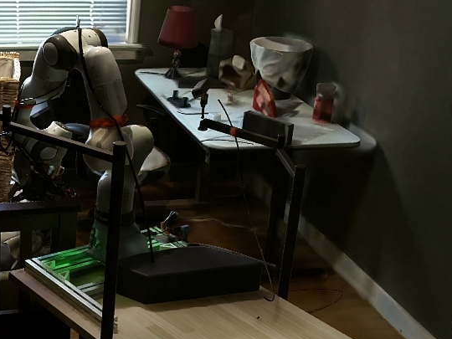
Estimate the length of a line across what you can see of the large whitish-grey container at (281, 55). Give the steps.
Physical span ≈ 24.4 cm
Opposite edges: (255, 68), (306, 68)
Span in the image = 306 − 255 = 51 px
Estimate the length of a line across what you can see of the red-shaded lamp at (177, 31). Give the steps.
Physical span ≈ 36.1 cm
Opposite edges: (177, 6), (177, 77)
Span in the image = 77 − 6 = 71 px
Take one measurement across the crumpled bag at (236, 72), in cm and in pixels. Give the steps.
Physical span ≈ 16.9 cm
Opposite edges: (236, 55), (236, 88)
Span in the image = 88 − 55 = 33 px
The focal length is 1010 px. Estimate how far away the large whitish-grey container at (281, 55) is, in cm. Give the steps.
Distance from the camera = focal length × physical span / span in the image = 1010 × 24.4 / 51 = 483.2 cm
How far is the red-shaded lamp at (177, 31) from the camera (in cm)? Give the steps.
Distance from the camera = focal length × physical span / span in the image = 1010 × 36.1 / 71 = 513.5 cm
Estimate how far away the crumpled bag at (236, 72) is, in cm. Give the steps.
Distance from the camera = focal length × physical span / span in the image = 1010 × 16.9 / 33 = 517.2 cm
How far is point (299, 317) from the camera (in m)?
2.90
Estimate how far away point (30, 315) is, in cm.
328.4
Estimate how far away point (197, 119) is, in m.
4.55
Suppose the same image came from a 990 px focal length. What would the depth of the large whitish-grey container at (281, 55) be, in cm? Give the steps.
Distance from the camera = focal length × physical span / span in the image = 990 × 24.4 / 51 = 473.6 cm
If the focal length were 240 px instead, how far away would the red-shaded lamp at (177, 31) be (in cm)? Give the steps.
Distance from the camera = focal length × physical span / span in the image = 240 × 36.1 / 71 = 122.0 cm
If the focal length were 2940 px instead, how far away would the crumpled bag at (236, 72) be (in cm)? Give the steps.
Distance from the camera = focal length × physical span / span in the image = 2940 × 16.9 / 33 = 1505.6 cm
